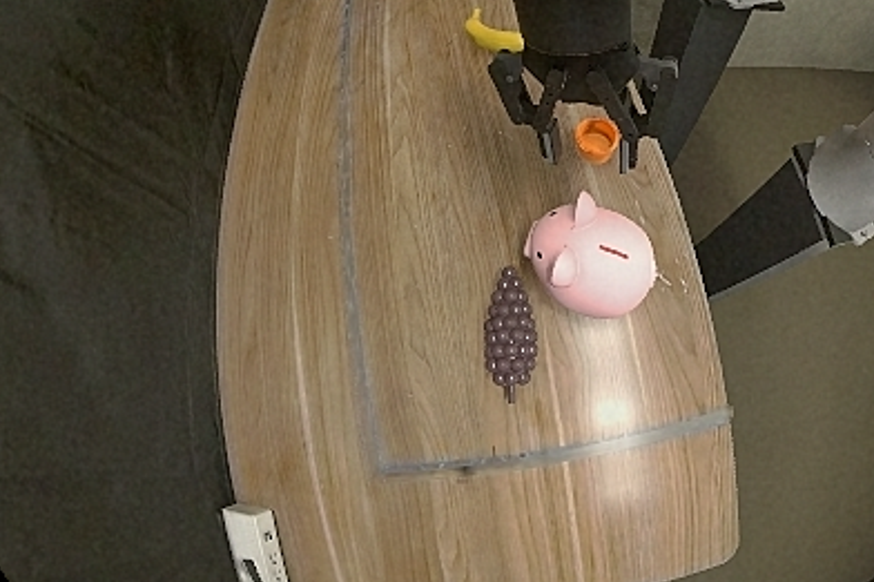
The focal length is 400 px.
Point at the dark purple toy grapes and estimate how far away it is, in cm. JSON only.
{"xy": [507, 315], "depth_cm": 43.8}
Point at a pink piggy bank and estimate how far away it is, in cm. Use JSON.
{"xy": [591, 255], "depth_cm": 38.0}
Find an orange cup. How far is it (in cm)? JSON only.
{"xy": [596, 146], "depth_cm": 53.1}
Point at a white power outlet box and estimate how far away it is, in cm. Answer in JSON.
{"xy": [259, 565], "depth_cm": 39.0}
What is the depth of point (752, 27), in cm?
124.4
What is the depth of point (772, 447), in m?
1.10
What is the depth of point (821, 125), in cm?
138.0
